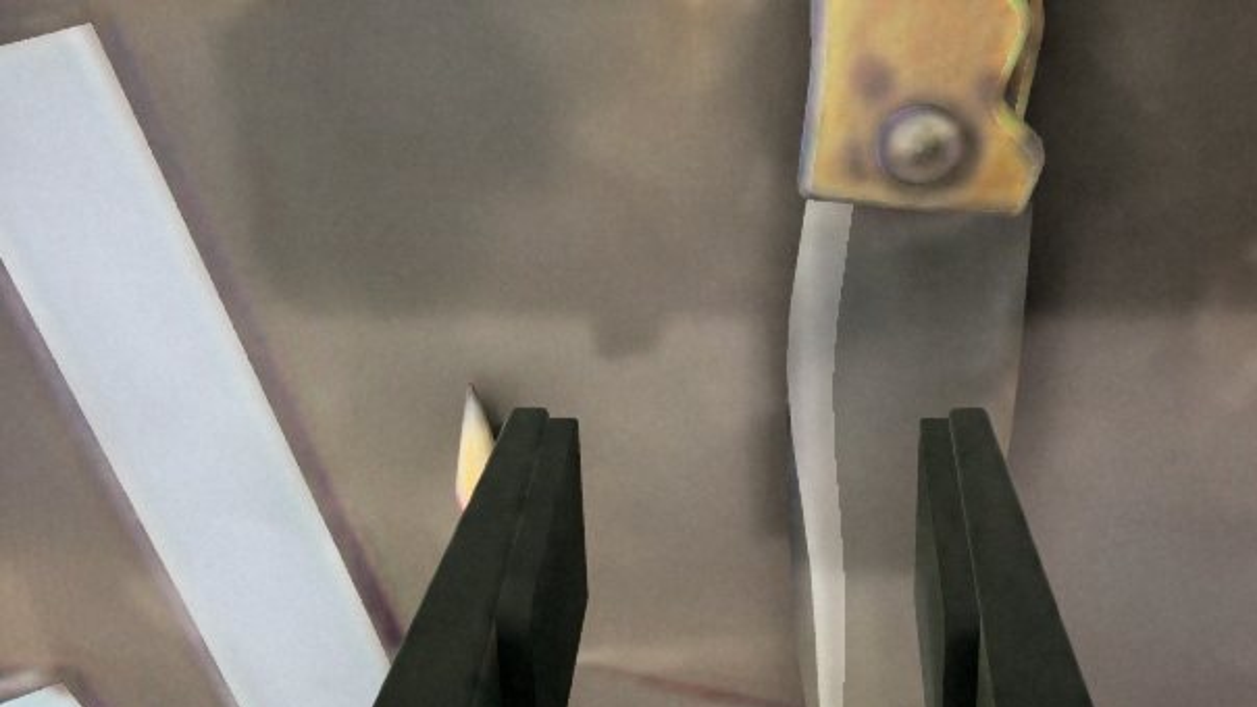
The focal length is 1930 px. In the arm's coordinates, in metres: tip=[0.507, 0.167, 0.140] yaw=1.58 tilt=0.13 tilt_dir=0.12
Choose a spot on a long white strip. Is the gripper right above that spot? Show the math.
Long white strip: at (290, 604)
Spot straight below the gripper: (752, 302)
Offset right in the image: about -0.064 m
Offset up in the image: about -0.045 m
Image right, in the arm's axes = (cos(yaw), sin(yaw)) = (cos(1.58), sin(1.58)) = (-0.009, 1.000)
Image up, in the arm's axes = (-sin(yaw), cos(yaw)) = (-1.000, -0.009)
Move = offset right * image right + offset up * image up = -0.064 * (-0.009, 1.000) + (-0.045) * (-1.000, -0.009) = (0.046, -0.064) m
Goal = tip + move = (0.507, 0.167) + (0.046, -0.064) = (0.553, 0.103) m
Distance to move = sqrt(0.046^2 + (-0.064)^2) = 0.079 m
Lined up (within 0.02 m)? 0.079 >= 0.02, so no
